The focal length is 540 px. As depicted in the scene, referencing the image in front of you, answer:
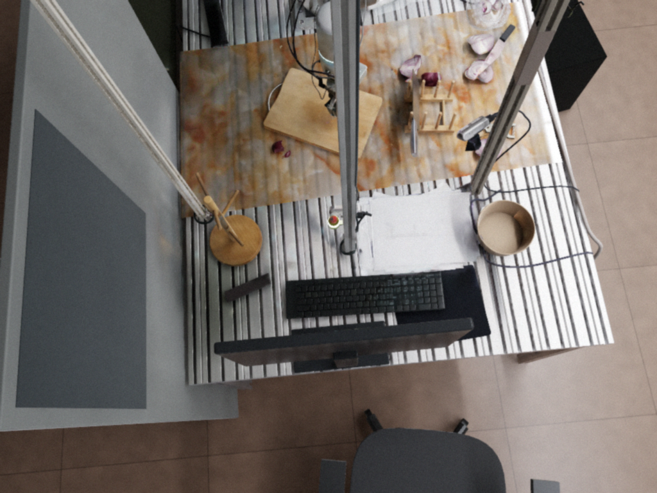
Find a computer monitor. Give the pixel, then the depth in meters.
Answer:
[321, 356], 1.360 meters

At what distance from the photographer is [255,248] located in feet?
5.344

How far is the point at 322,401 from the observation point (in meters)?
2.231

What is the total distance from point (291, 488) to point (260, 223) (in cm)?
112.9

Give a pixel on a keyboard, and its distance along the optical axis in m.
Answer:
(297, 296), 1.577 m

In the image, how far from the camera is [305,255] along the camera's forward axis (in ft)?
5.361

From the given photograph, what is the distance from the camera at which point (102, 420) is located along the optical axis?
1.023 m

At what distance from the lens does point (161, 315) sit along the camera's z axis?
4.658 feet

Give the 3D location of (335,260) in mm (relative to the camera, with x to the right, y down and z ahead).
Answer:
(22, 43, 1625)

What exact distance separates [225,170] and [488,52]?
3.133ft

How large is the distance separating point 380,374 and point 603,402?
0.898 metres

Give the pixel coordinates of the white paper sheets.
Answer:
(428,243)

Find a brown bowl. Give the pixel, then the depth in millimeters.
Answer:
[499, 217], 1637 millimeters

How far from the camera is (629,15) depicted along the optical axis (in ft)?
8.862

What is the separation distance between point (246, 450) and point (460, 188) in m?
1.347

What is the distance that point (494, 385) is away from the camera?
2218mm

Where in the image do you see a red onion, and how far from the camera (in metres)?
(482, 40), 1.780 metres

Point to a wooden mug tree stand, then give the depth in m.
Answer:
(239,237), 1.641 m

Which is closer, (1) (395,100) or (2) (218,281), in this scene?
(2) (218,281)

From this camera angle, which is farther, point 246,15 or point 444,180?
point 246,15

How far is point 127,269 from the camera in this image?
1.220 meters

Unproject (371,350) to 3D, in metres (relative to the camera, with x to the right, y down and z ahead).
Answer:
(0.107, 0.257, 1.337)
